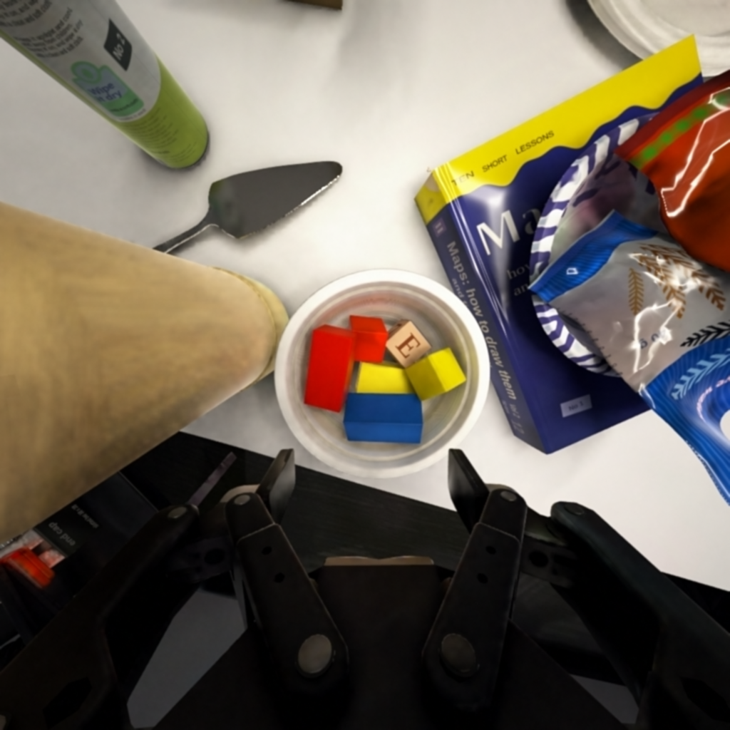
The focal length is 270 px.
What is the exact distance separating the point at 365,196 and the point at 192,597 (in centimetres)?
151.2

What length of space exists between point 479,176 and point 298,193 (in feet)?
0.45

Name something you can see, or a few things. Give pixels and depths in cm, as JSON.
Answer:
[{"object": "cake server", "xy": [273, 189], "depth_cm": 21.7}, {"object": "spray bottle", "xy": [161, 113], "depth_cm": 17.1}, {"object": "blue block", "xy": [361, 420], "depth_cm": 20.3}, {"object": "red block", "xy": [327, 353], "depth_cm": 19.4}, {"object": "letter block", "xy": [402, 348], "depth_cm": 21.7}, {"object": "red cube", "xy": [367, 336], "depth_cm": 20.7}]

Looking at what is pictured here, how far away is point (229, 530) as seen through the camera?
0.275 ft

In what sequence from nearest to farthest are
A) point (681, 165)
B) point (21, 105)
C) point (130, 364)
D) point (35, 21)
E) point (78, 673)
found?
point (78, 673)
point (130, 364)
point (35, 21)
point (681, 165)
point (21, 105)

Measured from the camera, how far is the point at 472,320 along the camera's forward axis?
0.19m

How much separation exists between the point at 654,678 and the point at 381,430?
0.16m

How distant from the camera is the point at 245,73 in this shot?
212mm

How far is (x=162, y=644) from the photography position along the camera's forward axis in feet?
3.01

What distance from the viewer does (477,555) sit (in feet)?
0.23

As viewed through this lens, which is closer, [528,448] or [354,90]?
[354,90]

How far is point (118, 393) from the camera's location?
0.07 m

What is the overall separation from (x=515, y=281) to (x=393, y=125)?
0.16m

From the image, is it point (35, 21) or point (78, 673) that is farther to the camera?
point (35, 21)

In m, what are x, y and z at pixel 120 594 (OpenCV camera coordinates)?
(-0.057, 0.053, 0.063)

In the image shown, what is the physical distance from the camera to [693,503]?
29.6 cm

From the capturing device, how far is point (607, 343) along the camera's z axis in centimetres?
16.8

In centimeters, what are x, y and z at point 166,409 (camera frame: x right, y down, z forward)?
(-6.7, 1.5, 9.2)
